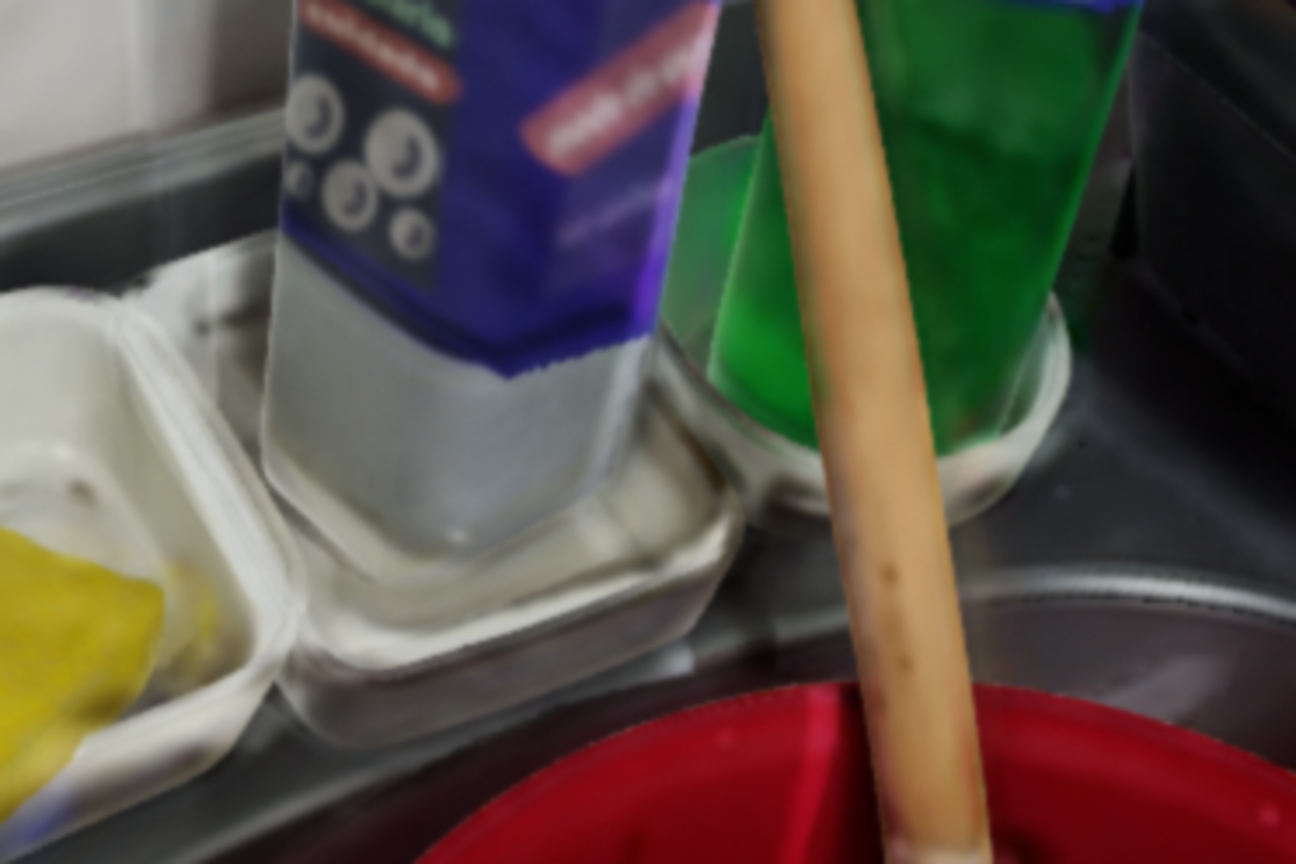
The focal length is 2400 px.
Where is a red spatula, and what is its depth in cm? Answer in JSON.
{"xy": [872, 451], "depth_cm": 39.8}
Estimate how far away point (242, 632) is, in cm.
42.2
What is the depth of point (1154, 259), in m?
0.536
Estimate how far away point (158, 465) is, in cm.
44.3
